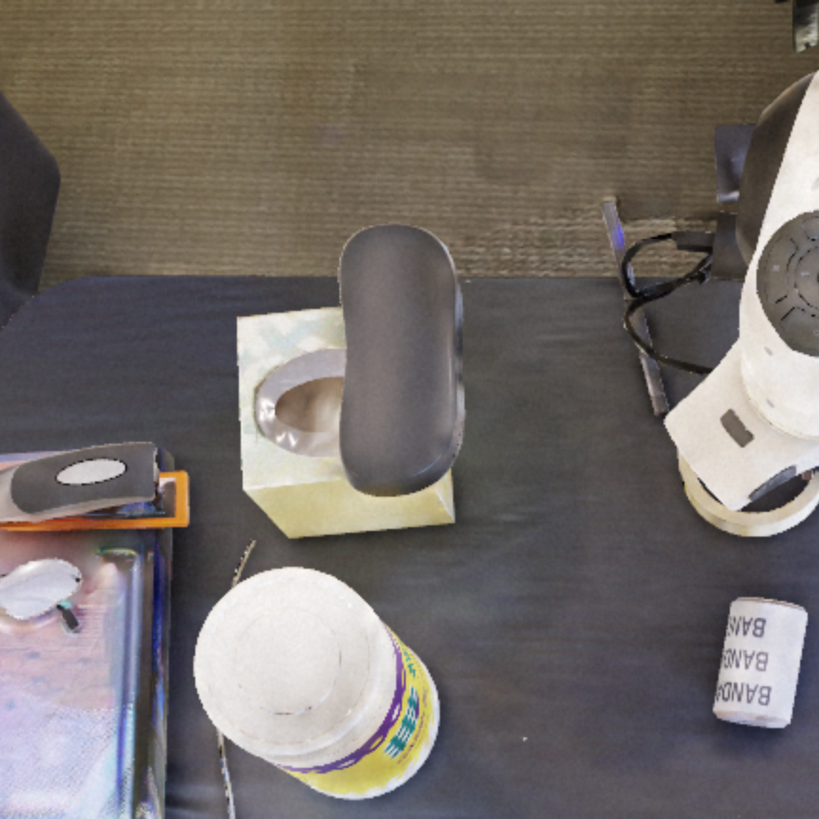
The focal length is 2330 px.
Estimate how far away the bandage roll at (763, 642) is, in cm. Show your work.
True size ≈ 7.7 cm
Endpoints: (750, 723), (771, 599)
Size in the image = √((771 - 750)² + (723 - 599)²) = 126 px
Distance from the camera = focal length · true size / size in the image = 2330 · 7.7 / 126 = 142.4 cm
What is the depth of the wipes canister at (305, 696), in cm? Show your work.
True size ≈ 10.1 cm
Endpoints: (251, 752), (381, 621)
Size in the image = √((381 - 251)² + (752 - 621)²) = 185 px
Distance from the camera = focal length · true size / size in the image = 2330 · 10.1 / 185 = 127.2 cm
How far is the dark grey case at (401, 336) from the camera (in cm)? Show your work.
True size ≈ 16.4 cm
Endpoints: (401, 223), (401, 494)
Size in the image = 494 - 223 = 271 px
Distance from the camera = focal length · true size / size in the image = 2330 · 16.4 / 271 = 141.0 cm
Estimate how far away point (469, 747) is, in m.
1.47
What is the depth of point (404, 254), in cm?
138.1
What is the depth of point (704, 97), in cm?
234.4
